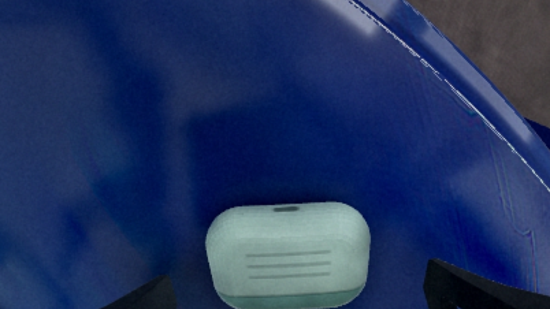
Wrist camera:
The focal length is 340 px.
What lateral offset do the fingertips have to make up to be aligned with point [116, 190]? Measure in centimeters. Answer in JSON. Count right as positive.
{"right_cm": -7.2}
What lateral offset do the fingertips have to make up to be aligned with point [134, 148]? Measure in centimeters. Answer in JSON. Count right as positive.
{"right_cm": -6.1}
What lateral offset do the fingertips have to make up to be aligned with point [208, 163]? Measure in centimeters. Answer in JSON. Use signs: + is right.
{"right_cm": -3.2}
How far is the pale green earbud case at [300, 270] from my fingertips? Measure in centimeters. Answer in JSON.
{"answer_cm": 0.7}
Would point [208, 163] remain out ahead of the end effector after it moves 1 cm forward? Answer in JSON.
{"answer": true}
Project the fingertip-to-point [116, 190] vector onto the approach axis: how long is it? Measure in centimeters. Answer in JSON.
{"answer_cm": 2.6}
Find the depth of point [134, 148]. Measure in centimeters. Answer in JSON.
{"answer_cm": 11.8}
